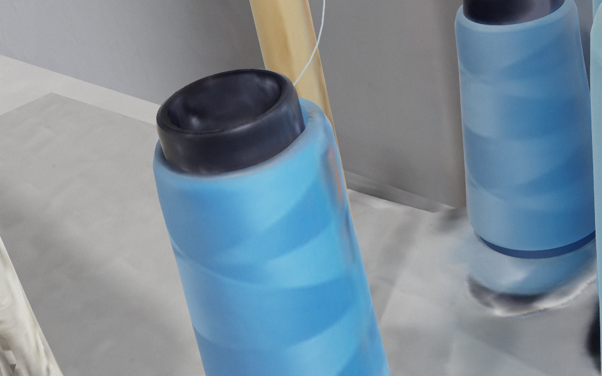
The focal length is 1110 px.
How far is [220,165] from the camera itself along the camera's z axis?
0.810 ft

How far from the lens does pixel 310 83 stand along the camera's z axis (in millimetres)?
337

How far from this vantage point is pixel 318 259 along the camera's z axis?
0.856 feet

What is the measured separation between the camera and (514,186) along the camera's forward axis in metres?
0.396

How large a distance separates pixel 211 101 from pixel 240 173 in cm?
3.1

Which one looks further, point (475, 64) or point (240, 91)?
point (475, 64)

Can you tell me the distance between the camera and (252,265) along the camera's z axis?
25.6 cm

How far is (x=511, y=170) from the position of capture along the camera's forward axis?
15.47 inches

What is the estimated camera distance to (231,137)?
0.799 ft

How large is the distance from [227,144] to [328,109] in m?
0.106

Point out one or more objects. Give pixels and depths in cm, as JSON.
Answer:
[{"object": "blue thread cone", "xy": [288, 225], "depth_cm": 25.3}]

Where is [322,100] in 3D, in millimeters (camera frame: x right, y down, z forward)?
(7, -27, 342)

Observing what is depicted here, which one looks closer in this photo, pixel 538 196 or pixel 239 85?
pixel 239 85

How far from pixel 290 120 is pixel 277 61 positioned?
85mm

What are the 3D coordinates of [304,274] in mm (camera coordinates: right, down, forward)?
(1, 20, 260)

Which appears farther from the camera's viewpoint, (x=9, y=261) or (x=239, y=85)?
(x=239, y=85)

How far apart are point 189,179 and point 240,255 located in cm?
2.1

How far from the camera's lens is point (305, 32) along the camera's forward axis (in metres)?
0.329
